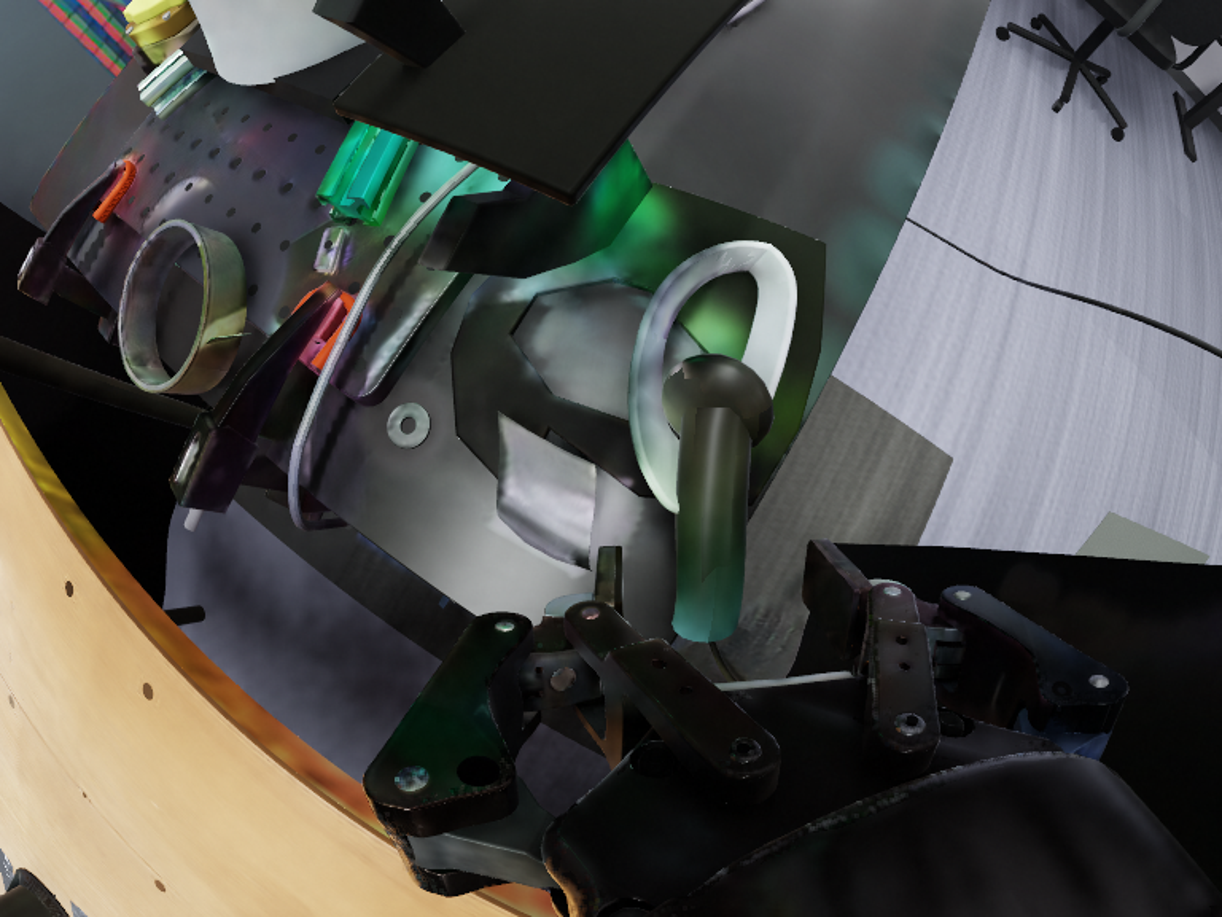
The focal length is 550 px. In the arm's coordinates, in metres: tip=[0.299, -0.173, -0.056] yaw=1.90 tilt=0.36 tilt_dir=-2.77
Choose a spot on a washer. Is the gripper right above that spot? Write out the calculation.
Washer: at (393, 435)
Where the gripper would land: (706, 568)
Offset right in the picture ≈ -0.118 m
Offset up in the picture ≈ 0.052 m
Picture right, in the arm's axes = (cos(yaw), sin(yaw)) = (cos(1.90), sin(1.90)) = (-0.323, 0.946)
Picture up, in the arm's axes = (-sin(yaw), cos(yaw)) = (-0.946, -0.323)
Move = offset right × picture right + offset up × picture up = -0.118 × (-0.323, 0.946) + 0.052 × (-0.946, -0.323) = (-0.011, -0.128) m
Target = tip + move = (0.299, -0.173) + (-0.011, -0.128) = (0.288, -0.301) m
Length of the move = √((-0.011)² + (-0.128)²) = 0.128 m
Lined up (within 0.02 m)? 0.128 ≥ 0.02, so no
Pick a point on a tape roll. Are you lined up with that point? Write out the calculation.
Tape roll: at (228, 322)
Where the gripper would land: (706, 568)
Offset right in the picture ≈ -0.198 m
Offset up in the picture ≈ 0.102 m
Picture right, in the arm's axes = (cos(yaw), sin(yaw)) = (cos(1.90), sin(1.90)) = (-0.323, 0.946)
Picture up, in the arm's axes = (-sin(yaw), cos(yaw)) = (-0.946, -0.323)
Move = offset right × picture right + offset up × picture up = -0.198 × (-0.323, 0.946) + 0.102 × (-0.946, -0.323) = (-0.033, -0.220) m
Target = tip + move = (0.299, -0.173) + (-0.033, -0.220) = (0.266, -0.393) m
Length of the move = √((-0.033)² + (-0.220)²) = 0.222 m
Lined up (within 0.02 m)? 0.222 ≥ 0.02, so no
